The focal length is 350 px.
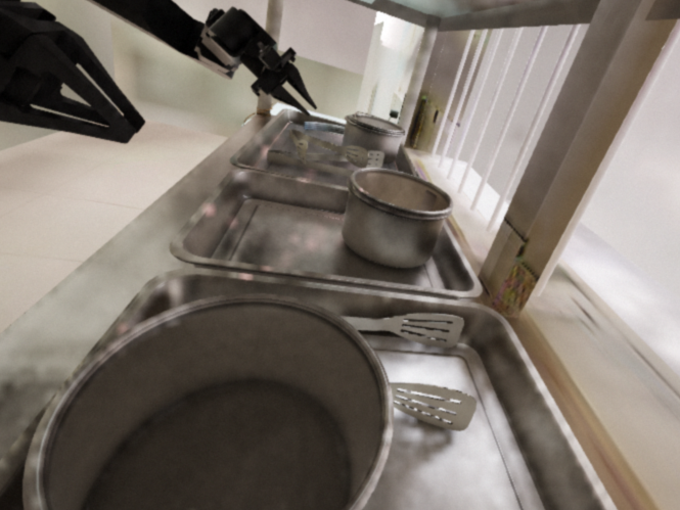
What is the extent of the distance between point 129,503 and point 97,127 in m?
0.266

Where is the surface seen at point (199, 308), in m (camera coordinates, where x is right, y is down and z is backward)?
(-0.092, 0.034, -0.281)

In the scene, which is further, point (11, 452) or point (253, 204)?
point (253, 204)

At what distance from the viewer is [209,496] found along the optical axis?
26.8 centimetres

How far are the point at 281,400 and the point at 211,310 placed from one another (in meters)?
0.105

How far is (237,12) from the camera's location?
1.989 ft

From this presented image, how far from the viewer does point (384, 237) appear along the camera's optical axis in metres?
0.510

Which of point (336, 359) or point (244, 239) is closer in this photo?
point (336, 359)

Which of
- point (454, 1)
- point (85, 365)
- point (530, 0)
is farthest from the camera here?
point (454, 1)

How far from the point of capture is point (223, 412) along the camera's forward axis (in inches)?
12.46

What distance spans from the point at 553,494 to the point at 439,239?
39.8 centimetres

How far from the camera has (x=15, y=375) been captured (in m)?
0.330

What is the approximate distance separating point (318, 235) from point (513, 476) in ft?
1.325

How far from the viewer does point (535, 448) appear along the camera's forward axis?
30.6 centimetres

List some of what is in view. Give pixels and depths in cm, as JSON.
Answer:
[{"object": "single steel pot", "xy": [193, 462], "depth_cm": 28.4}]

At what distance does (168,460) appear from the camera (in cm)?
28.4

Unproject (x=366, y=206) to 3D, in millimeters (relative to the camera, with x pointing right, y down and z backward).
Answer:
(49, -74, -506)

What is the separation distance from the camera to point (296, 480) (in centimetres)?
27.8
